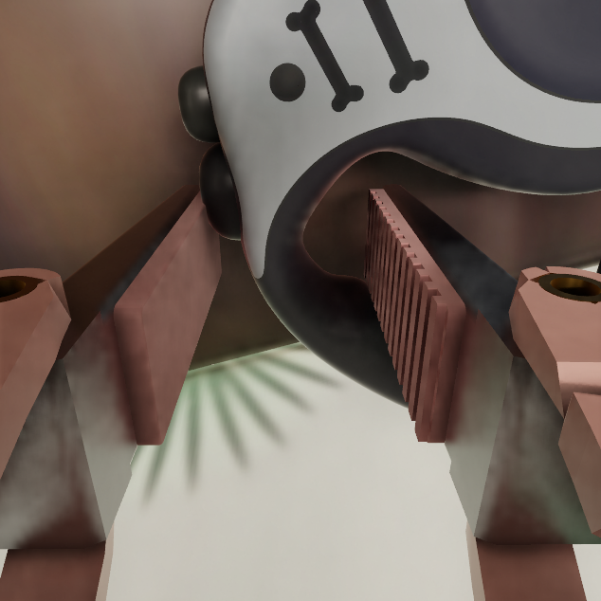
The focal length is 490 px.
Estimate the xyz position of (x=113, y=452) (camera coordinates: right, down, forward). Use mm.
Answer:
(-20, 16, 53)

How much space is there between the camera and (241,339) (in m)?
0.156

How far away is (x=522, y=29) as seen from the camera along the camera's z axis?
7.0cm

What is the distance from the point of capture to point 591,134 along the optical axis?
0.080 meters

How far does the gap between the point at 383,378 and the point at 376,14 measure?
0.069m

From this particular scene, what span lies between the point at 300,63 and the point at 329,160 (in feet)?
0.050

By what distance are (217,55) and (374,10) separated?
23 mm

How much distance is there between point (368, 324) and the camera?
10.3 centimetres

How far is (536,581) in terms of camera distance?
4.8cm

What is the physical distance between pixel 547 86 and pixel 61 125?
0.347 feet

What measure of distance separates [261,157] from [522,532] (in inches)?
2.45

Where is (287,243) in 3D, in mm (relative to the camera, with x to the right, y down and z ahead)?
(-2, -11, 91)

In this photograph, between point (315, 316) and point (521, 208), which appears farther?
point (521, 208)

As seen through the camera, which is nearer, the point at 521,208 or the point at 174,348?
the point at 174,348

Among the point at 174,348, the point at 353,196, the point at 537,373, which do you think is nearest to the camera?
the point at 537,373

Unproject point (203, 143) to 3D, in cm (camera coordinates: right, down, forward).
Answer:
(-2.4, -4.0, 12.4)

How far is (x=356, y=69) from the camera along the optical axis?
2.87 inches

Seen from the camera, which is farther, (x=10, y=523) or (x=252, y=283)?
(x=252, y=283)

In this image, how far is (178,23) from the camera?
11.1cm

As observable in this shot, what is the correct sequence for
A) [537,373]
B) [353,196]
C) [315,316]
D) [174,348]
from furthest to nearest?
[353,196] > [315,316] > [174,348] > [537,373]

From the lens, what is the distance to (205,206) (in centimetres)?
9.2

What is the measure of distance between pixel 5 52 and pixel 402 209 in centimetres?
9.6

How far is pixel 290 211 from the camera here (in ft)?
0.281
